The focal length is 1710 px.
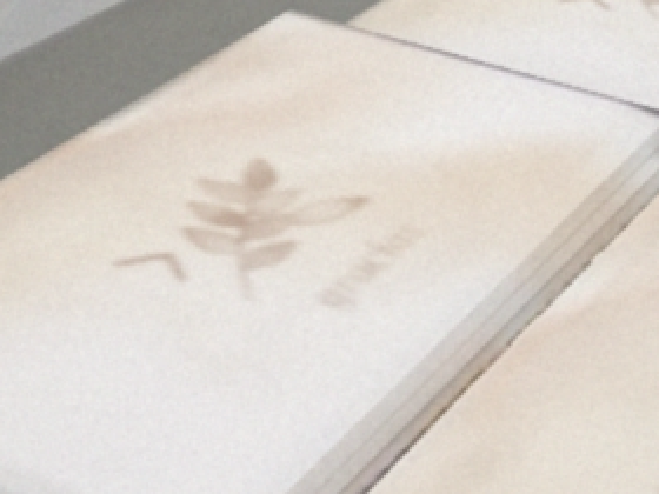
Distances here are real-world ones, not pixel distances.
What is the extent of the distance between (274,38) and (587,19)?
43 millimetres

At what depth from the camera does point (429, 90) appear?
0.19 metres

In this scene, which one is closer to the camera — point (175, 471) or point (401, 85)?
point (175, 471)

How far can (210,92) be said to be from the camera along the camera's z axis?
0.19 metres

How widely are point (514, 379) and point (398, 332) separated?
1.2 cm

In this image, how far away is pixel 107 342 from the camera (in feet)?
0.49

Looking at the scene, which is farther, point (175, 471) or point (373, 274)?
point (373, 274)

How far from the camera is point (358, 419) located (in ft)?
0.46

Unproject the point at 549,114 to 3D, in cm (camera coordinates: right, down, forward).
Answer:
(2.4, -1.5, 18.7)

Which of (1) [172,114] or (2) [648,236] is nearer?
(2) [648,236]

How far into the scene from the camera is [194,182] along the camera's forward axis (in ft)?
0.57

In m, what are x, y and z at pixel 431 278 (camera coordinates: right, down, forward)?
(0.009, 0.003, 0.158)

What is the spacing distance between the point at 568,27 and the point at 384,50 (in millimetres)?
29

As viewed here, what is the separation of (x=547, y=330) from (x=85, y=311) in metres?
0.04

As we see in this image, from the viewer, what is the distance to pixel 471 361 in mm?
153

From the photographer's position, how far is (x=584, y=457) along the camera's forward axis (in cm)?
13.6

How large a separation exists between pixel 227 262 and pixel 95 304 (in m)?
0.01

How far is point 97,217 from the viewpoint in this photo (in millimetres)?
168

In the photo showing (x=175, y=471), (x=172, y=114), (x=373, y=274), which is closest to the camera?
(x=175, y=471)

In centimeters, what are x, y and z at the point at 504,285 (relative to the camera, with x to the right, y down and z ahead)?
(1.6, 0.4, 15.9)

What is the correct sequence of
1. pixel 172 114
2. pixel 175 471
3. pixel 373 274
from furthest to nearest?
pixel 172 114 > pixel 373 274 > pixel 175 471

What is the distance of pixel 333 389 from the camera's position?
0.14 meters
